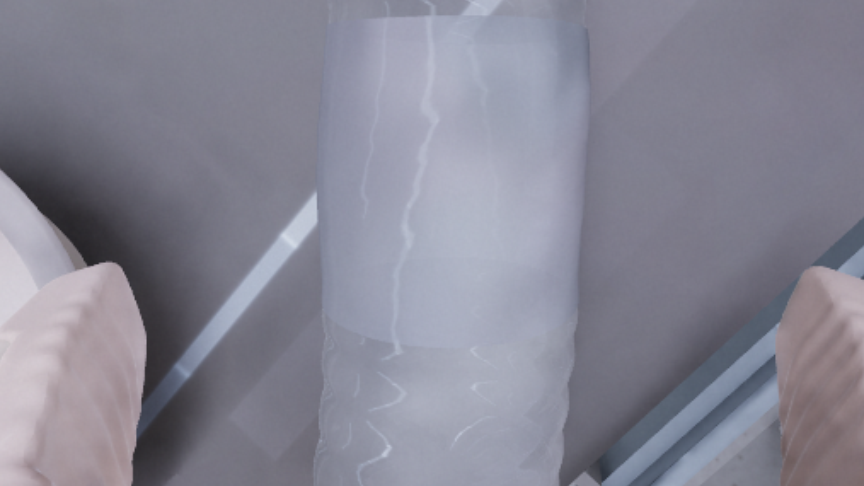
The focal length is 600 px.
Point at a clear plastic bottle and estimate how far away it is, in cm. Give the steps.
Position in the image: (481, 260)
Opposite edges: (317, 158), (585, 169)
Span in pixels = √((585 − 317)² + (169 − 158)²) = 268 px
Physical span ≈ 6.1 cm
Distance from the camera = focal length × physical span / span in pixels = 600 × 6.1 / 268 = 13.7 cm
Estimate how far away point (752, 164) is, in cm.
16.9
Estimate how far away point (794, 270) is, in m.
0.171
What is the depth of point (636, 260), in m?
0.178
